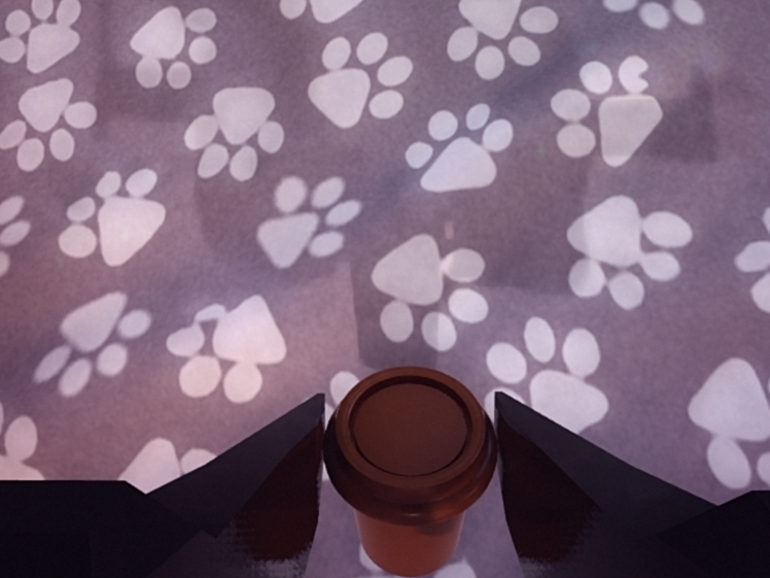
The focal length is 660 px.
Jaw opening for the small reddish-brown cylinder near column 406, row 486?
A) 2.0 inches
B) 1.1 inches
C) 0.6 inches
B)
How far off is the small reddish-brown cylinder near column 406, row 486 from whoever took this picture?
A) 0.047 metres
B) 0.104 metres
B)
